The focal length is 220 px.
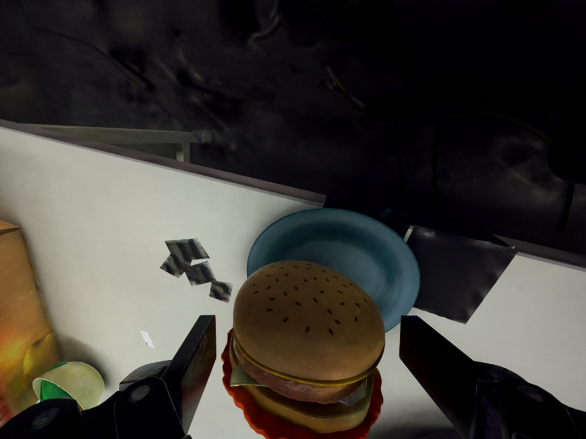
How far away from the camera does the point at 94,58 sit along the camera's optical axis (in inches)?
34.53

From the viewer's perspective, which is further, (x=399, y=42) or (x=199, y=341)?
(x=399, y=42)

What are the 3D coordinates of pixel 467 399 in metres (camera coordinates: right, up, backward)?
(0.052, -0.054, -0.071)

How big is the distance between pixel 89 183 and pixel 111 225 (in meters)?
0.038

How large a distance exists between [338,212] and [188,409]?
102mm

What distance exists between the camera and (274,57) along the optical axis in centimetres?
76.9

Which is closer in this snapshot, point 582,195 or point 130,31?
point 582,195

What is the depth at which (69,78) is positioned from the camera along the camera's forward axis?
926 mm

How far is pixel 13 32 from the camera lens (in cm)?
89.9

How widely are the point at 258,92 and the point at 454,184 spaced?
782 mm

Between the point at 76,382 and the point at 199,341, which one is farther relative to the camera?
the point at 76,382

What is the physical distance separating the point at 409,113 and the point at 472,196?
14.30 inches

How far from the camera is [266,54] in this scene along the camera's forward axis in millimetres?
770

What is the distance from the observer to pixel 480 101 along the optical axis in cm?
72.5

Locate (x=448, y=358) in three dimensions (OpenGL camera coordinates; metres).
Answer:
(0.051, -0.046, -0.077)

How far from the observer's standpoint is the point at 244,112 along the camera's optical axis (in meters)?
0.848

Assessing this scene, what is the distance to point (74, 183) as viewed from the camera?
16.2 cm
